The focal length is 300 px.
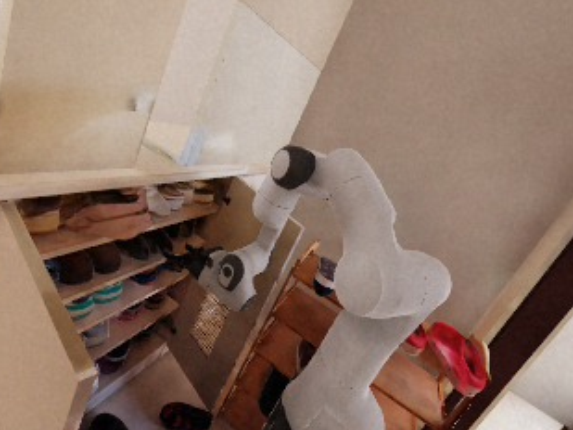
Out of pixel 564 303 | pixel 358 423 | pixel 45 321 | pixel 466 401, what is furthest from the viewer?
pixel 564 303

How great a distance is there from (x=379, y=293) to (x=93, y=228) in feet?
2.28

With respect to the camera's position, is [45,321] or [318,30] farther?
[318,30]

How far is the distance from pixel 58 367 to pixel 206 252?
0.59 meters

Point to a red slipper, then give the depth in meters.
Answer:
(451, 354), 0.948 meters

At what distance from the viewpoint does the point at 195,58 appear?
160.7 cm

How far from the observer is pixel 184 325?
54.27 inches

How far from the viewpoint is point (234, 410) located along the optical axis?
54.78 inches

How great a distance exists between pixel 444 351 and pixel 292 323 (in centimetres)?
51.8

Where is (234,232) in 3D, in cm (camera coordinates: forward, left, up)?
(116.5, 18.8, -6.0)

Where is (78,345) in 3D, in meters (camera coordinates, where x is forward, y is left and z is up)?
(0.386, 0.241, -0.150)

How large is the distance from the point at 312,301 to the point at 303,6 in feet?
3.70

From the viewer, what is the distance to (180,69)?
1.66 meters

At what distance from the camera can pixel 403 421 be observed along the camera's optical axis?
120.9 cm

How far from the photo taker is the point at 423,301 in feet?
1.58

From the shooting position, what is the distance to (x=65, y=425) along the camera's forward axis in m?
0.38

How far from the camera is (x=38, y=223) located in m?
0.69

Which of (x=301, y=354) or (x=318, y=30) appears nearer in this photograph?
(x=318, y=30)
